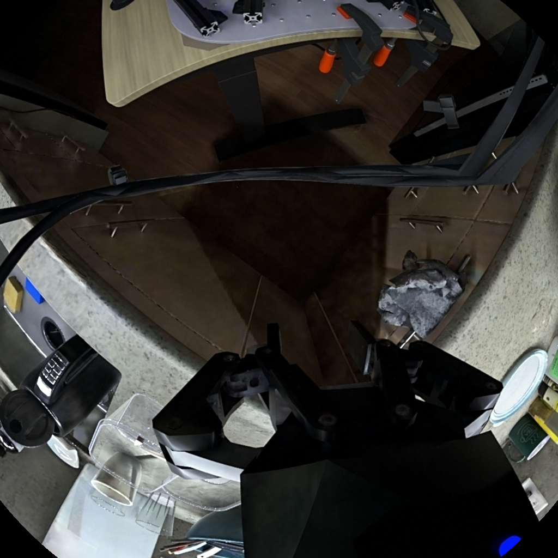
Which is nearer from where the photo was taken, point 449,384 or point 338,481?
point 338,481

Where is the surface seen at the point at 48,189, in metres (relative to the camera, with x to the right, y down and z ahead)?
(-0.523, -0.202, 0.354)

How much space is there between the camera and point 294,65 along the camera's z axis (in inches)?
34.22

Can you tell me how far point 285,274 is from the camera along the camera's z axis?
1.13 m

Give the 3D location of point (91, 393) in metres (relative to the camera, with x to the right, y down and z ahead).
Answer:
(-0.355, 0.217, 0.332)

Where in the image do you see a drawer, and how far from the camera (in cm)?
[47, 144], 49.4 cm

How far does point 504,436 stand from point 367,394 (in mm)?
753

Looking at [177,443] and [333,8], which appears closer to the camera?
[177,443]

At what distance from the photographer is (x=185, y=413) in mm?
70

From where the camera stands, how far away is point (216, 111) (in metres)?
0.93

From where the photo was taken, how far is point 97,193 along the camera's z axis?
0.238 ft

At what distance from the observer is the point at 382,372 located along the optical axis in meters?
0.09

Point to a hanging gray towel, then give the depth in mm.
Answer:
(429, 289), 349 mm

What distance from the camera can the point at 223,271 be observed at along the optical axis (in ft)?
2.42

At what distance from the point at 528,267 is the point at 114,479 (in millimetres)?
794

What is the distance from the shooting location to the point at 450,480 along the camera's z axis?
0.02 m

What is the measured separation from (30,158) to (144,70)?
0.51m

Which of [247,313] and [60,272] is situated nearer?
[60,272]

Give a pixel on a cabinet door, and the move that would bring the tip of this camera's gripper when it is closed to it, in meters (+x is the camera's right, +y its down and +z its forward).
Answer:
[190,255], offset (-0.273, -0.105, 0.497)

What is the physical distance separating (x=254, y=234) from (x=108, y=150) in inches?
36.98

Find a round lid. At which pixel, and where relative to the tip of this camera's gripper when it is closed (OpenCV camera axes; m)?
(520,389), offset (0.505, 0.204, 0.143)
